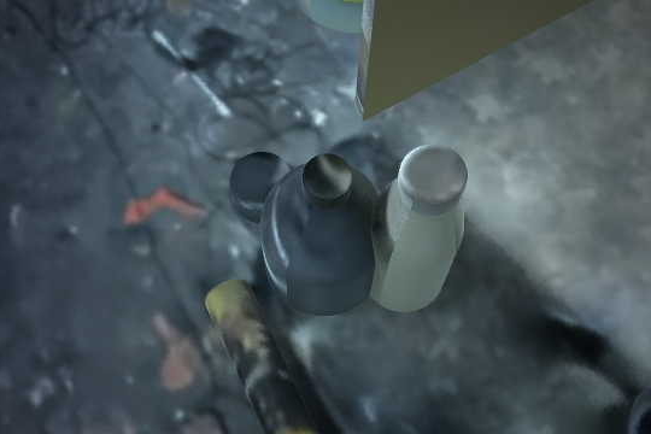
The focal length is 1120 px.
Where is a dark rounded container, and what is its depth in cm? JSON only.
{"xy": [304, 235], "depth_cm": 55.6}
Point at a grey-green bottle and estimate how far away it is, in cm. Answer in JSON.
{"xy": [411, 275], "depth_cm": 57.2}
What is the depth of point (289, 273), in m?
0.58
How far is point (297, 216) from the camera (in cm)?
55.3
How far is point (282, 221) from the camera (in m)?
0.56
